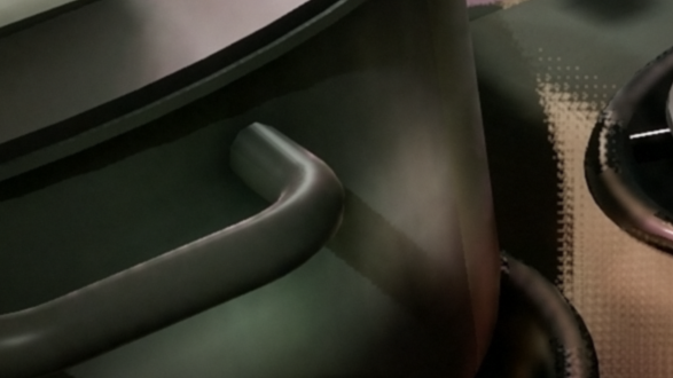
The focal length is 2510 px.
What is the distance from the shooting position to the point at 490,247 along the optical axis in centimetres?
47.8

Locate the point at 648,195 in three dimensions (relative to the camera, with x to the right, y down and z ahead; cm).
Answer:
(7.2, 0.1, 58.0)

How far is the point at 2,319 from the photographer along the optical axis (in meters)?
0.356

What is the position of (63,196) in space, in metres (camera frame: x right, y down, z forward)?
(-0.042, 0.001, 0.386)

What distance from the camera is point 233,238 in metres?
0.362

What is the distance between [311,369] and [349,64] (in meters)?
0.052

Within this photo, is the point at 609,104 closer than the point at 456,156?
No

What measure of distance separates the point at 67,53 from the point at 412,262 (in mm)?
75

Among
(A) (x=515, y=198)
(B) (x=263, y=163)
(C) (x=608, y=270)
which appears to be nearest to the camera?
(B) (x=263, y=163)

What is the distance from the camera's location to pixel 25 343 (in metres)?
0.353

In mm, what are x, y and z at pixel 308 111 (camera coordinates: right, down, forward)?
(-4, -13, 409)

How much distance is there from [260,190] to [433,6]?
6.8 cm

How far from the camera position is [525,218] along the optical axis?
57.7cm

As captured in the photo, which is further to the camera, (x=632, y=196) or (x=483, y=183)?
(x=632, y=196)

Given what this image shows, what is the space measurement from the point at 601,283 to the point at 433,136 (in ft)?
0.349

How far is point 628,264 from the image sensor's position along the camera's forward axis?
0.542 meters

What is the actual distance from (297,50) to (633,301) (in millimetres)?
147

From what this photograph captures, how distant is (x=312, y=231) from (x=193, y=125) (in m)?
0.036

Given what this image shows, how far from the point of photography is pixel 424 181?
441 mm

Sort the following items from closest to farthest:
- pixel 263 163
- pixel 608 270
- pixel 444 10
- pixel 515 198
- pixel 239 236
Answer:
pixel 239 236 → pixel 263 163 → pixel 444 10 → pixel 608 270 → pixel 515 198

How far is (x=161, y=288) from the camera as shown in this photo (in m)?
0.358

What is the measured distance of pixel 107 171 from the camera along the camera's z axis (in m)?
0.388

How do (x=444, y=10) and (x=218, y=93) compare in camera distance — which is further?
(x=444, y=10)
